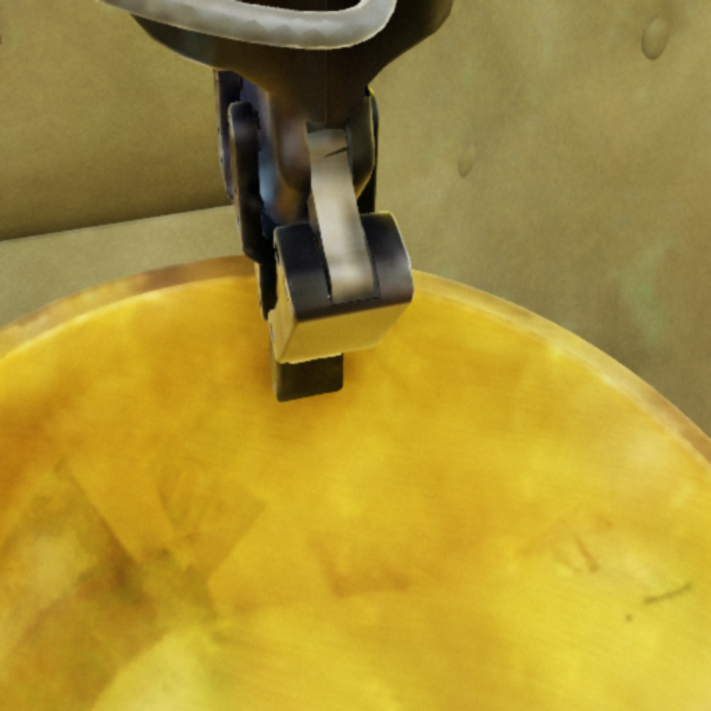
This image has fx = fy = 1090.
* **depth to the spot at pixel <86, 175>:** 65.5 cm
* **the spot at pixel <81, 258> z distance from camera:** 66.0 cm
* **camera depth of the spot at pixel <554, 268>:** 50.4 cm
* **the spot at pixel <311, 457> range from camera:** 36.2 cm
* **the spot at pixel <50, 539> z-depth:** 32.8 cm
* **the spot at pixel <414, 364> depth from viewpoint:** 34.1 cm
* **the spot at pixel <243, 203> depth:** 26.6 cm
